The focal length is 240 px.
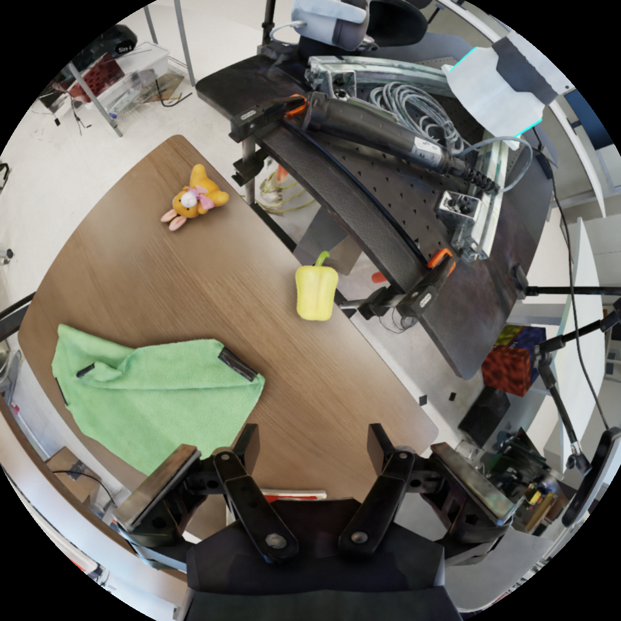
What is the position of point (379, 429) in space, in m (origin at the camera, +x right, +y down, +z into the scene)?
(0.042, 0.072, 0.129)

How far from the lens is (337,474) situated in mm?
294

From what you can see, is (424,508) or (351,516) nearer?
(351,516)

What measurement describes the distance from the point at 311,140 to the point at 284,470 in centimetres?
42.6

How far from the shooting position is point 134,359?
0.227 m

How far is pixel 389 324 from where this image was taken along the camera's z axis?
1082mm

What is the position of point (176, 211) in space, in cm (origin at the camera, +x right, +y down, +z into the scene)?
(-15.4, -11.4, 23.0)

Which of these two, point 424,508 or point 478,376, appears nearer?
point 424,508

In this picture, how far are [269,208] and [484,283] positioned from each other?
893mm

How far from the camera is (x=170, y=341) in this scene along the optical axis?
0.815 feet

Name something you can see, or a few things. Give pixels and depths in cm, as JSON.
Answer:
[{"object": "grey cable", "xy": [489, 140], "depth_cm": 16.6}, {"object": "black cylinder", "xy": [369, 120], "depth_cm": 18.7}, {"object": "green cloth", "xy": [162, 410], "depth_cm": 24.5}, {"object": "yellow bell pepper", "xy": [312, 285], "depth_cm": 23.8}]

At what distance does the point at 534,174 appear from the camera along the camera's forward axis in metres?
0.343

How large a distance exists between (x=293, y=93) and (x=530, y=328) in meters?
1.703

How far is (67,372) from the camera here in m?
0.211

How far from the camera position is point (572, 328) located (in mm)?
423

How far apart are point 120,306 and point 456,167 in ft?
1.450

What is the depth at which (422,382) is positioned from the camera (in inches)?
44.59

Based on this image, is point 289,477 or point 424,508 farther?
point 424,508
